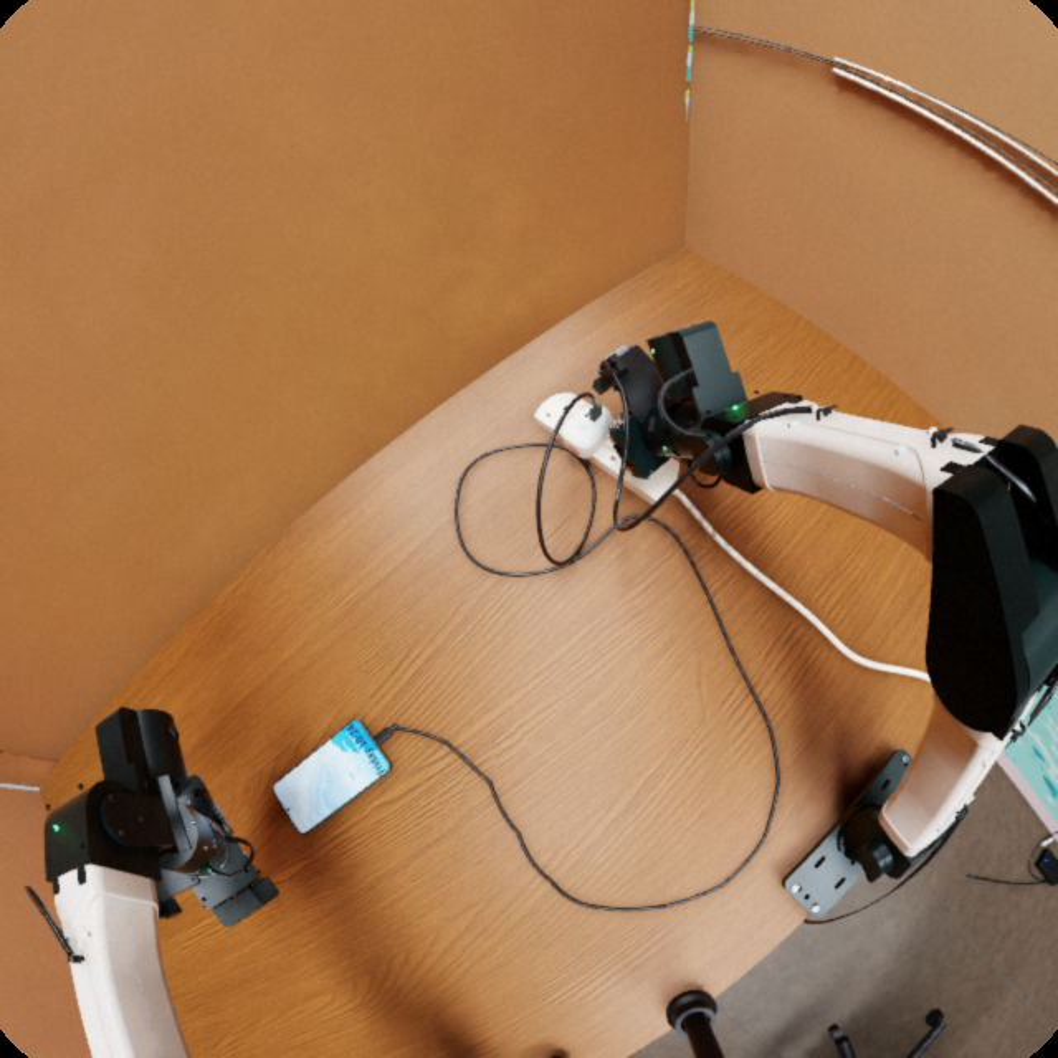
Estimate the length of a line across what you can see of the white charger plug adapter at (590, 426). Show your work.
Actual size ≈ 6.9 cm
Opposite edges: (568, 449), (608, 410)
Apparent size = √((608 - 568)² + (449 - 410)²) = 56 px
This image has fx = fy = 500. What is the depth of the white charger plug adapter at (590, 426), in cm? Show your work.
Depth = focal length × actual size / apparent size = 500 × 6.9 / 56 = 61.6 cm
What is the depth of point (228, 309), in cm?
40.0
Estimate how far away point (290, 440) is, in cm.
56.9
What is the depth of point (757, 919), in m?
0.384
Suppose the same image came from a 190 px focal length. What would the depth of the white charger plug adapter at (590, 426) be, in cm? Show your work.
Depth = focal length × actual size / apparent size = 190 × 6.9 / 56 = 23.4 cm
